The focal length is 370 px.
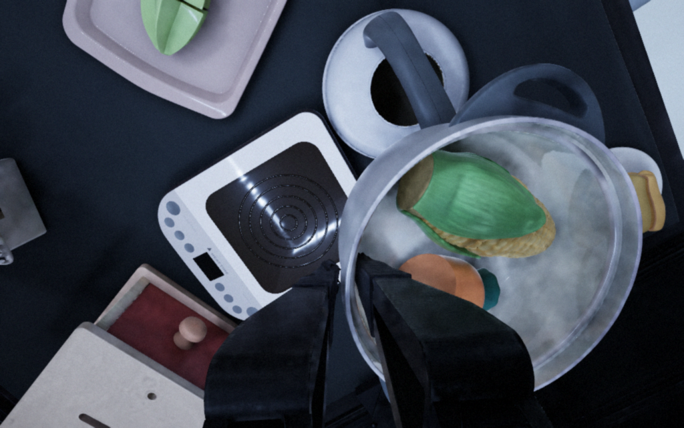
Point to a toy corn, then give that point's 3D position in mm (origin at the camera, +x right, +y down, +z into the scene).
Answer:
[471, 224], at (49, 4, 141)

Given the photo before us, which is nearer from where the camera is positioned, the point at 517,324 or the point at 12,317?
the point at 517,324

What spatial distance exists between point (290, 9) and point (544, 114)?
254mm

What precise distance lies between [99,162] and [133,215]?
0.057 meters

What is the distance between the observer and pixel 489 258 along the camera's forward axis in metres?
0.198

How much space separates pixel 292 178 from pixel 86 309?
0.888ft

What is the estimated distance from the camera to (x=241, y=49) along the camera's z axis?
318 mm

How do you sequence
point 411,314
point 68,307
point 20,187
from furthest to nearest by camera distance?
point 68,307, point 20,187, point 411,314

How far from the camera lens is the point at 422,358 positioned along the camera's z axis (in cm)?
7.0

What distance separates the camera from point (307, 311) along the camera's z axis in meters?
0.096

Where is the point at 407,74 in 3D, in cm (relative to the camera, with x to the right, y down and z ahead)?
(3.8, -8.2, 21.8)

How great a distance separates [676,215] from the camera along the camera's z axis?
1.255ft

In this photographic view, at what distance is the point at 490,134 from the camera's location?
172 millimetres

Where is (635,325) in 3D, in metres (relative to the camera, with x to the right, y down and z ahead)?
(0.337, 0.128, 0.428)

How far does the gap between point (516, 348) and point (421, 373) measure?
0.059 feet

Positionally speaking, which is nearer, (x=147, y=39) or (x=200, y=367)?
(x=147, y=39)

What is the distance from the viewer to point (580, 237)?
0.544ft

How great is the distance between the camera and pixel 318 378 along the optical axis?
0.109 m
